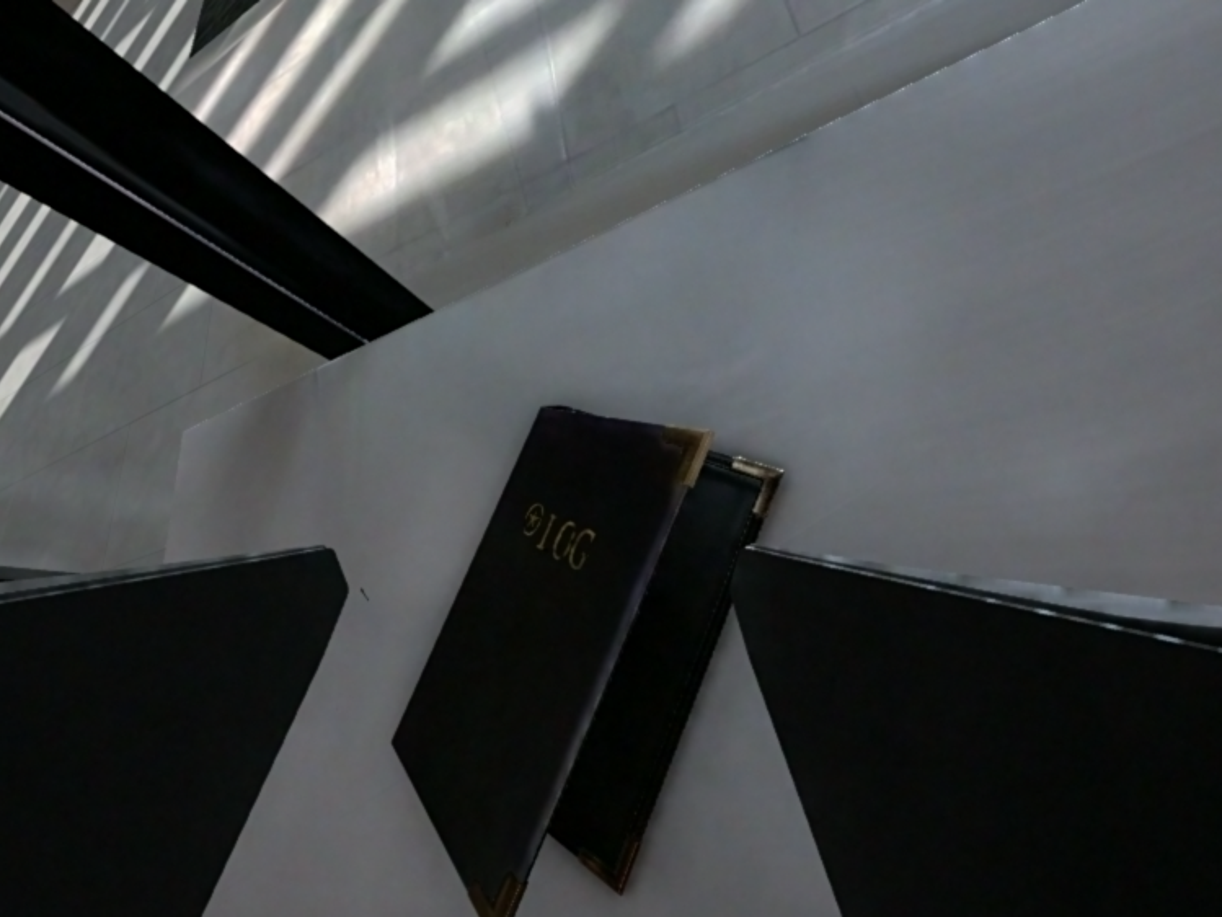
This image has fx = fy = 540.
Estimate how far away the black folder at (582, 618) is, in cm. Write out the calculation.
Physical size ~ 22.1 cm
Endpoints: (473, 905), (657, 424)
Size in the image = sqrt((657 - 473)**2 + (905 - 424)**2) = 515 px
Depth = focal length * physical size / size in the image = 540 * 22.1 / 515 = 23.2 cm
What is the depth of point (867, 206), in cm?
30.6
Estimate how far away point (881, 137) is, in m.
0.31
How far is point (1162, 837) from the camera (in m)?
0.03
